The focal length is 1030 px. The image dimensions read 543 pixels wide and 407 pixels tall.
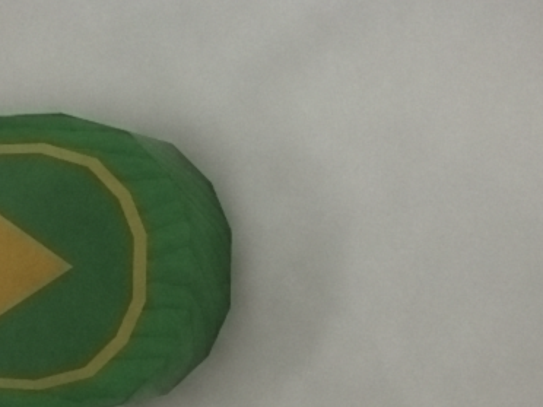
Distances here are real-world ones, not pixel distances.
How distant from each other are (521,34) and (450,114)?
0.78 inches

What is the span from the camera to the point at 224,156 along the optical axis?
0.216m

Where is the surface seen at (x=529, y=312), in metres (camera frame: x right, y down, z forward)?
(0.048, 0.020, 0.193)

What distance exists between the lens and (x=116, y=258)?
19.9cm

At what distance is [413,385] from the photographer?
19.9 cm

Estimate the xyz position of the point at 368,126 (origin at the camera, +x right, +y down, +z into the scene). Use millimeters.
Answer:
(19, -15, 206)

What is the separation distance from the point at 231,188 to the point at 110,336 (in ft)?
0.132

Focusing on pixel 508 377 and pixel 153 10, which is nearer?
pixel 508 377

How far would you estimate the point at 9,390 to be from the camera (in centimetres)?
20.5

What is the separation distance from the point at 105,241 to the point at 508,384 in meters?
0.081

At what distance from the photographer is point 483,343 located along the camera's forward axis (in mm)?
195

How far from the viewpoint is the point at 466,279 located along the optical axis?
197 mm

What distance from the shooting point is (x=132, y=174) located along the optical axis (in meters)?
0.199

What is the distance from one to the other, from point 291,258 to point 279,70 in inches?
1.52

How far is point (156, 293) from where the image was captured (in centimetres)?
19.6

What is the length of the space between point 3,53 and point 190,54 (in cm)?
4.7

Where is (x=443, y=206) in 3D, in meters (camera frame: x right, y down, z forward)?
(0.033, 0.001, 0.200)

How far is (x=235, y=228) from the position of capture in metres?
0.214

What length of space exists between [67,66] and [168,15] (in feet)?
0.086
